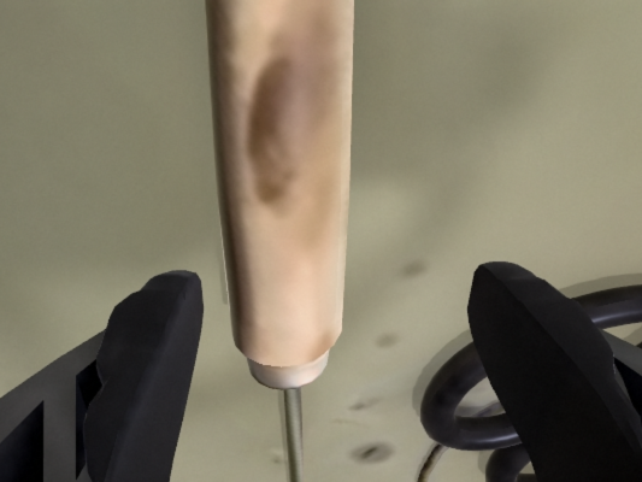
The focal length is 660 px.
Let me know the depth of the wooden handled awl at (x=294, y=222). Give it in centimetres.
~11.2 cm
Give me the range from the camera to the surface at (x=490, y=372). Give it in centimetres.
~8.6 cm
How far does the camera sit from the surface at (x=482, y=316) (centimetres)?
~8.7 cm
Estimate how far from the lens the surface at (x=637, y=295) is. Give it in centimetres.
~15.4 cm
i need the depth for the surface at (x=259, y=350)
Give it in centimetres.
~13.2 cm
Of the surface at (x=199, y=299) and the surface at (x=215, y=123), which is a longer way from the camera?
the surface at (x=215, y=123)
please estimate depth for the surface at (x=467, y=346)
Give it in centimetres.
~16.2 cm
